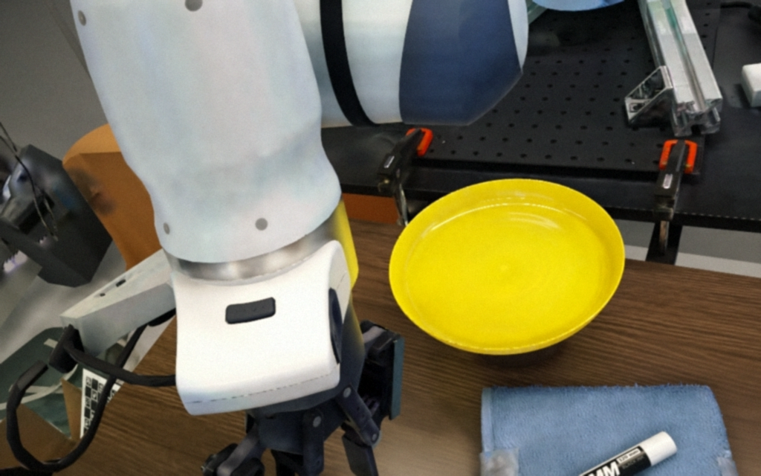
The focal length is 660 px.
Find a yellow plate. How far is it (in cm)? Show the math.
Position in the image: (482, 239)
Edges: (389, 267), (624, 267)
Size in the image = 624 - 389 = 235 px
Physical size ≈ 18.4 cm
Depth = focal length · physical size / size in the image = 660 · 18.4 / 235 = 51.7 cm
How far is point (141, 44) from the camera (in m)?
0.23
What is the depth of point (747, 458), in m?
0.46
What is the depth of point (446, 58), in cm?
29.2
